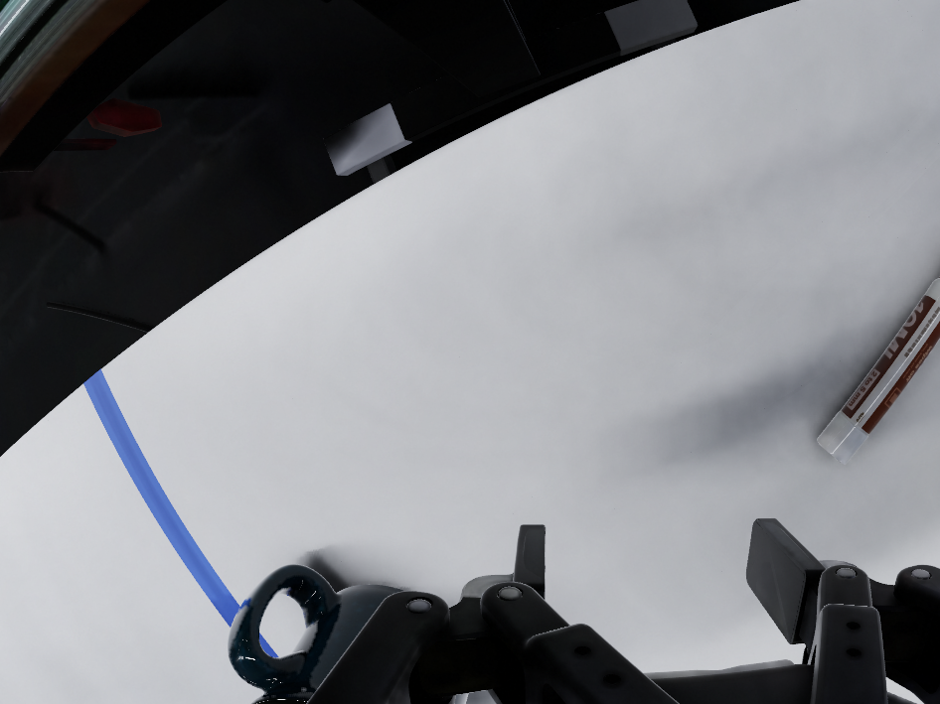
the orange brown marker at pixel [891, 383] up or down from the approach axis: up
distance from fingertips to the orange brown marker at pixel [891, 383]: 13.4 cm
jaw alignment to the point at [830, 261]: 9.0 cm right and 9.0 cm up
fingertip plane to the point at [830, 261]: 6.6 cm
